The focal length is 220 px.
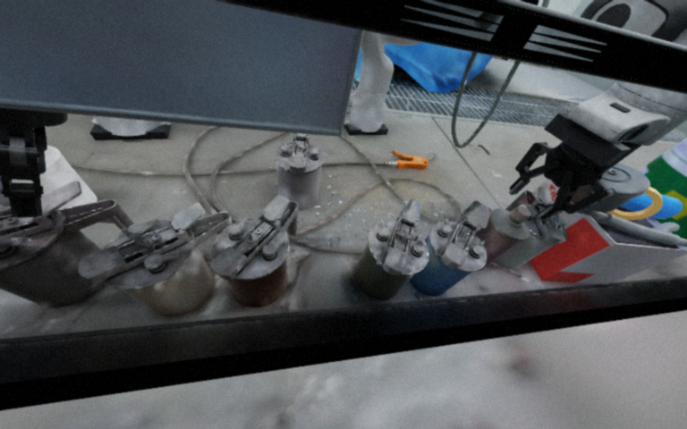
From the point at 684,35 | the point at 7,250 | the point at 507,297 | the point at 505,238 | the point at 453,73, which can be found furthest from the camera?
the point at 453,73

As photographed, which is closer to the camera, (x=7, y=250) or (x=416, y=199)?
(x=7, y=250)

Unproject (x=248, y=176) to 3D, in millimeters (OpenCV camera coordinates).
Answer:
(-274, -109, 646)

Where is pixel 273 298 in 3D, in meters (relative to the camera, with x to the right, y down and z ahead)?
(-0.133, 0.161, 0.426)

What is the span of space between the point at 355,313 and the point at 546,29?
0.455 metres

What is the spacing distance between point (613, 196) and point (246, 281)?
0.635 meters

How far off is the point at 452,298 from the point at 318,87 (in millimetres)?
511

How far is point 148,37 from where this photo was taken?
0.154 m

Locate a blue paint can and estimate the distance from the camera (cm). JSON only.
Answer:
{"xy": [456, 249], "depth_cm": 40.5}

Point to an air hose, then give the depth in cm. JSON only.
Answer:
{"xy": [235, 155], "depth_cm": 67.7}

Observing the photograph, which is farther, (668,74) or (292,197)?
(292,197)

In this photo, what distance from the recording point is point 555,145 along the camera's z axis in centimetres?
119.6

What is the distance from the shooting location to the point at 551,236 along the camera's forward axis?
0.477 metres

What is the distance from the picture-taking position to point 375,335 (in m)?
0.432

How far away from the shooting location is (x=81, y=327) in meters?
0.362

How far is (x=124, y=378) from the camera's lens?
1.328 feet

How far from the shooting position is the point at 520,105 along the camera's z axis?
5.205 feet

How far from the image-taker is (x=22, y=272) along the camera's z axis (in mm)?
301

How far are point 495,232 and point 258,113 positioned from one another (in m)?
0.506
